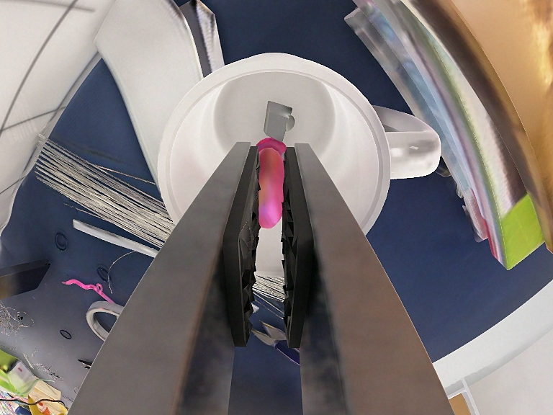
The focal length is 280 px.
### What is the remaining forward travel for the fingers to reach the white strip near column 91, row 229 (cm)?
It's 11.0 centimetres.

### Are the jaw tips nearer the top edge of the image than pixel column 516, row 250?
Yes.

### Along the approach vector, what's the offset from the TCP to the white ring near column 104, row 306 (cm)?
Close to 11.0 centimetres.

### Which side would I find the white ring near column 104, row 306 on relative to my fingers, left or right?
From what I can see, left.

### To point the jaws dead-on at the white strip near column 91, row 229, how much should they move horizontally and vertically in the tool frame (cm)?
The sideways and vertical offset from the gripper's axis to the white strip near column 91, row 229 is 16.4 centimetres to the left and 8.6 centimetres down.

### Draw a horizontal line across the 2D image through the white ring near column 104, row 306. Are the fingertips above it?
Yes.

